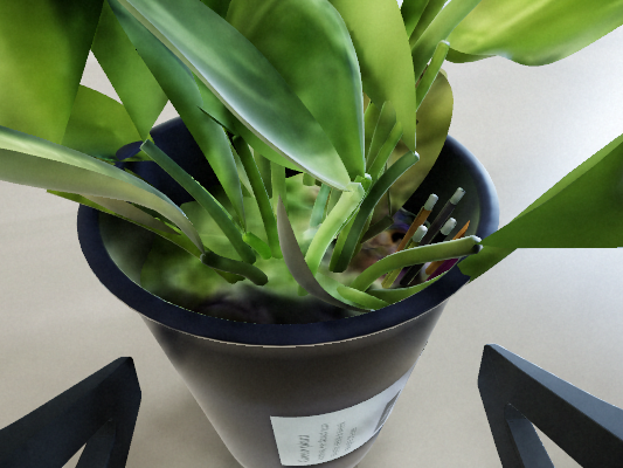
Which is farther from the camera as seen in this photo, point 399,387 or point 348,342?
point 399,387

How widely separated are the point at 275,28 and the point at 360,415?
88 millimetres

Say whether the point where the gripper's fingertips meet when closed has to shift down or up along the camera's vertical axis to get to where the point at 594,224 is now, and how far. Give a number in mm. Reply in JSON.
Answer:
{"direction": "up", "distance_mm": 36}

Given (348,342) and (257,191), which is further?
(257,191)

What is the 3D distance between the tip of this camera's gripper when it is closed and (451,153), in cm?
6.7

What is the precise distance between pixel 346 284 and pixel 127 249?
0.179ft

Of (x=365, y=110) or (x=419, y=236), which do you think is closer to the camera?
(x=419, y=236)

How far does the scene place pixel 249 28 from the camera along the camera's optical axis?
0.078 meters

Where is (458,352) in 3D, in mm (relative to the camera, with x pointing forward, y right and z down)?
(185, 64, 51)

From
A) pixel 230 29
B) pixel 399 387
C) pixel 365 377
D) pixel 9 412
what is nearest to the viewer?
pixel 230 29

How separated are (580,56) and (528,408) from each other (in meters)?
0.515

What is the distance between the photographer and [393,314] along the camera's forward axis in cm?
7.1

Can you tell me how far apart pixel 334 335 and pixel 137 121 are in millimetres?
61

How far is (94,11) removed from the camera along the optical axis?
0.061m

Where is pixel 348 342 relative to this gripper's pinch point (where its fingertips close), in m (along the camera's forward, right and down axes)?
(-0.037, 0.007, -0.016)

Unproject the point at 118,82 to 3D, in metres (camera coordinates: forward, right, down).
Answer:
(0.083, -0.037, -0.029)

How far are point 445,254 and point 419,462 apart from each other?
112 millimetres

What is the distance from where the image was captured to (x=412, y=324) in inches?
3.22

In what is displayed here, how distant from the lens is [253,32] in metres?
0.077

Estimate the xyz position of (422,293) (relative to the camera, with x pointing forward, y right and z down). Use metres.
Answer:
(0.075, 0.019, 0.010)

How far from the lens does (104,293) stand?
213 mm

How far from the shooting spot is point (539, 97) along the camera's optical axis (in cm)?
38.9

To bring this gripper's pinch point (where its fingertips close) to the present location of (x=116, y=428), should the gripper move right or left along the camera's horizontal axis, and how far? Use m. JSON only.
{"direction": "left", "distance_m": 0.044}

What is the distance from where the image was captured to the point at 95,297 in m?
0.211

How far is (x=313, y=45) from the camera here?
73 millimetres

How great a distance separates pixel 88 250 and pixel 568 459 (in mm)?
168

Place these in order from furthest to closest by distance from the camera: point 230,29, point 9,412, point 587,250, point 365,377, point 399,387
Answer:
point 587,250
point 9,412
point 399,387
point 365,377
point 230,29
